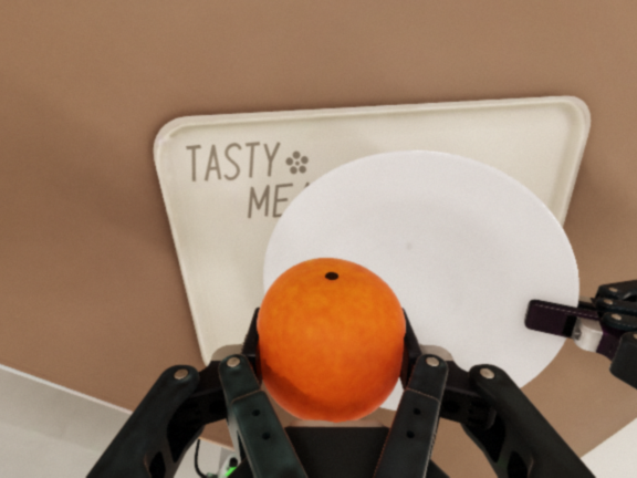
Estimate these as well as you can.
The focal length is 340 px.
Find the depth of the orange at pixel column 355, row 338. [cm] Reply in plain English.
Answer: The range from the camera to the orange at pixel column 355, row 338 is 13.2 cm.
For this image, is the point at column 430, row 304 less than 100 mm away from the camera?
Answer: No.
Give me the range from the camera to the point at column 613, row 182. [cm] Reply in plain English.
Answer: The range from the camera to the point at column 613, row 182 is 35.1 cm.
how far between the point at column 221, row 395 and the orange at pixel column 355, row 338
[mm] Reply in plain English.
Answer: The distance of the point at column 221, row 395 from the orange at pixel column 355, row 338 is about 55 mm.
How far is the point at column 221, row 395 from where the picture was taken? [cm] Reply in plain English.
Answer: From the viewpoint of this photo, the point at column 221, row 395 is 12.7 cm away.
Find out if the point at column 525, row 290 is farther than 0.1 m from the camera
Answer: Yes.
